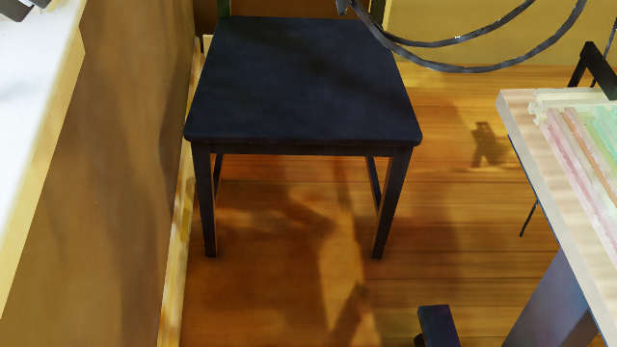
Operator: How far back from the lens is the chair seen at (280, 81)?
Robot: 139 centimeters or so.
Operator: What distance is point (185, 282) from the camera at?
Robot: About 156 centimeters.
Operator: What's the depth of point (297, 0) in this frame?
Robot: Roughly 201 centimeters from the viewpoint.
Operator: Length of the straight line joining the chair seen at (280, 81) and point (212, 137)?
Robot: It's about 22 centimeters.
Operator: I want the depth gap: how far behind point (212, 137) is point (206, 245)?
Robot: by 31 centimeters
